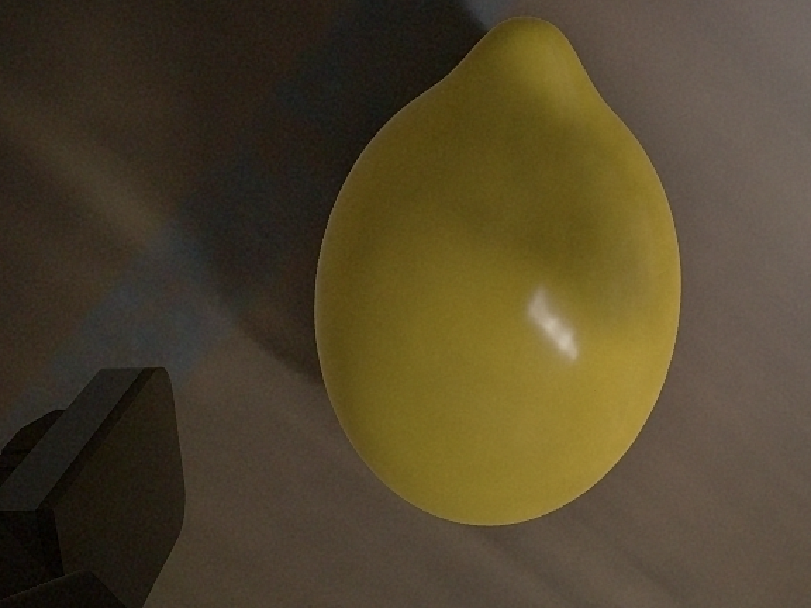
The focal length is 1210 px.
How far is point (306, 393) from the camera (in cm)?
24.8
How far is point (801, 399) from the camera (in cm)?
25.0
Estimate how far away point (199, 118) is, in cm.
22.8
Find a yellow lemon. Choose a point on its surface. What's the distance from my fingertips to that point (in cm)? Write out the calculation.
Where the fingertips would meet: at (527, 411), depth ≈ 15.3 cm
Yellow lemon: at (468, 297), depth ≈ 17.7 cm
Ahead = object depth − fingertip depth = 17.7 − 15.3 = 2.4 cm
Right of the fingertips ≈ -0.9 cm
Down from the fingertips ≈ -1.5 cm
Total distance = √(ahead² + right² + down²) = √(2.4² + (-0.9)² + (-1.5)²) = 3.0 cm
